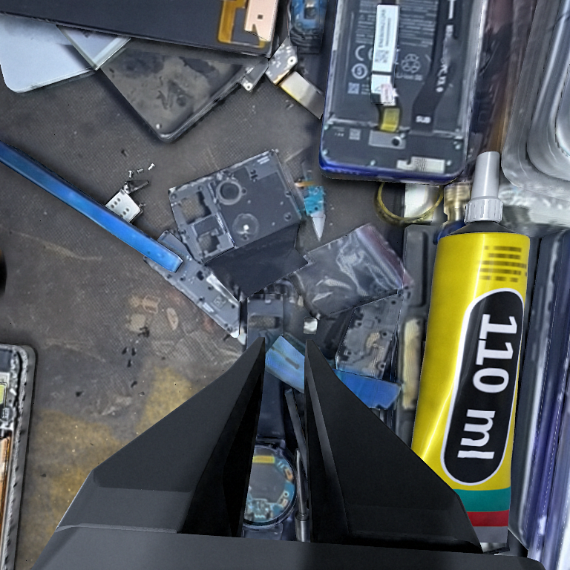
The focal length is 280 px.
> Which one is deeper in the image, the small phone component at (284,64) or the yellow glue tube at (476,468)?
The more distant is the small phone component.
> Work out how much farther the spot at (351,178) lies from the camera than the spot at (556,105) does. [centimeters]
It's 4.5 centimetres deeper.
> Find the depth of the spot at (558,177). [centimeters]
Estimated at 10.5 centimetres.
